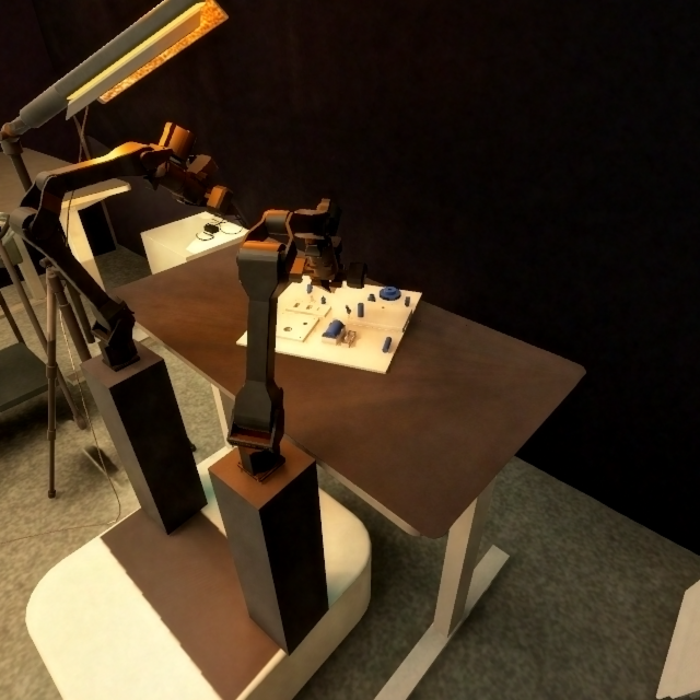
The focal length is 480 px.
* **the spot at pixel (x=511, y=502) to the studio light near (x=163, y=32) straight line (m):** 1.77
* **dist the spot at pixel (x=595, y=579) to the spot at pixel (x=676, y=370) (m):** 0.73
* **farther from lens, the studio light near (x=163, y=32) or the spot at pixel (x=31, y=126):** spot at pixel (x=31, y=126)
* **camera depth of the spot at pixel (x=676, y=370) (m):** 1.39
